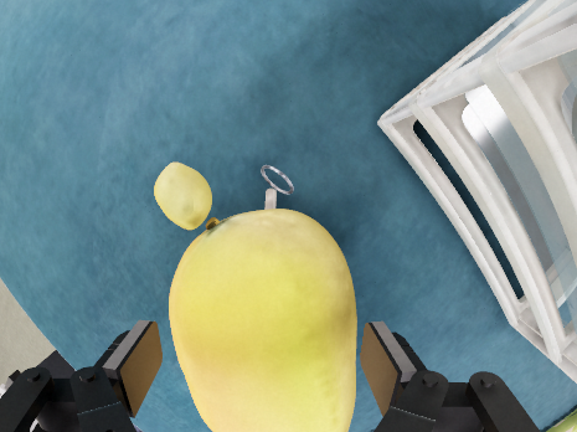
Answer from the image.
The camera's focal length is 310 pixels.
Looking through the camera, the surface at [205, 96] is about 0.19 metres away.
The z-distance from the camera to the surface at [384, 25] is 0.18 metres.
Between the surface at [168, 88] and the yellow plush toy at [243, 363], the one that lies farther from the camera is the surface at [168, 88].
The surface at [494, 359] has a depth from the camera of 0.22 metres.
